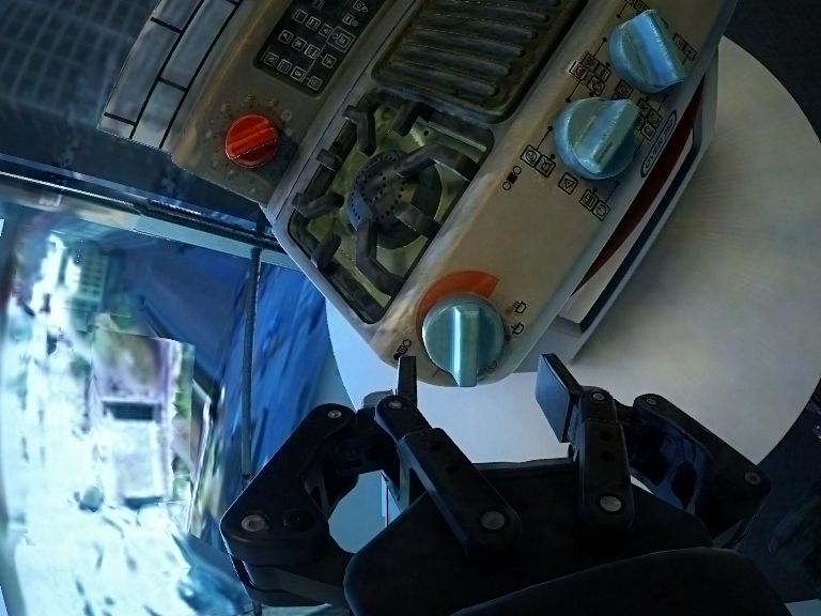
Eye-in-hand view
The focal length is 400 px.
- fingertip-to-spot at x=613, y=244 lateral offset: 0.099 m to the right.
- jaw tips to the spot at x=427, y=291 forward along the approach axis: 0.034 m.
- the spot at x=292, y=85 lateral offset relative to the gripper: 0.120 m to the left.
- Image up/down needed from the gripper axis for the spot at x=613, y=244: Up.
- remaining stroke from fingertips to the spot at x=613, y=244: 0.072 m.
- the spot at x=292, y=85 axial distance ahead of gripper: 0.148 m.
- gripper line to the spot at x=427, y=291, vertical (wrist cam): 0.028 m up.
